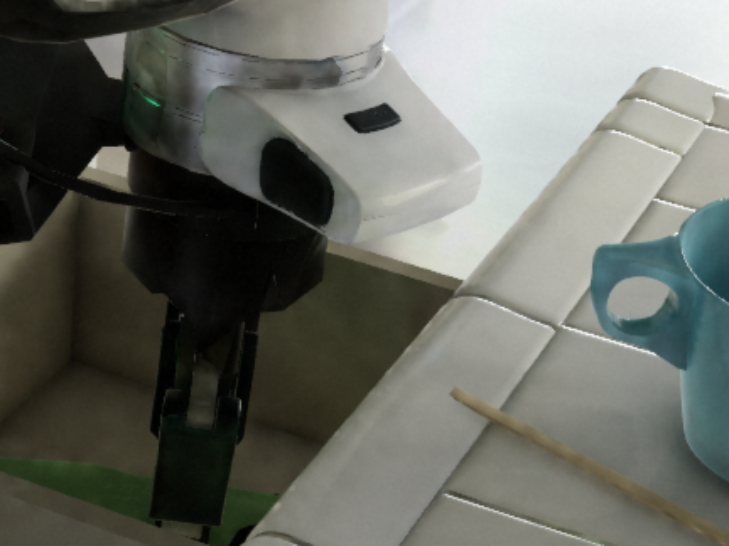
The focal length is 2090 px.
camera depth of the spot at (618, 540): 587 millimetres
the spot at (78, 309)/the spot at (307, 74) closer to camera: the spot at (307, 74)
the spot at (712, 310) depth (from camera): 587 millimetres
